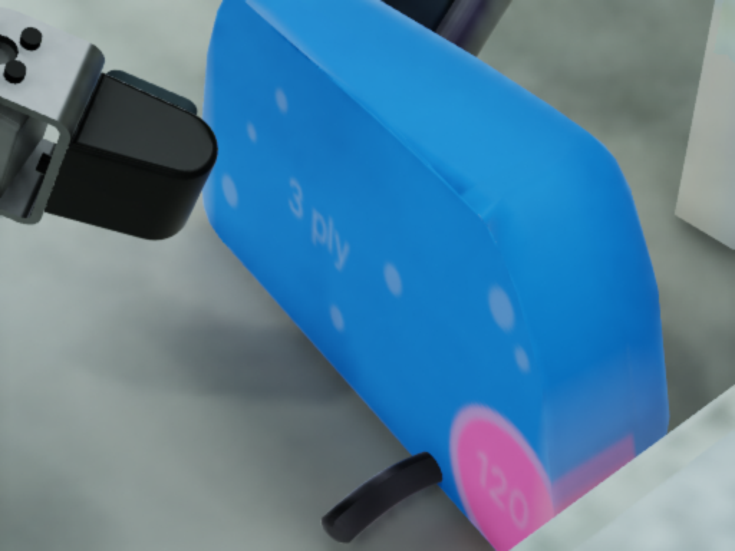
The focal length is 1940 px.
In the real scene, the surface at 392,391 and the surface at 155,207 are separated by 75 mm, point to point.
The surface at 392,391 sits 406 mm from the camera.
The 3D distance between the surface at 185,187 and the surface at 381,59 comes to 59 mm.
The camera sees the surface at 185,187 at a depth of 352 mm.
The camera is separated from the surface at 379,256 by 391 mm.
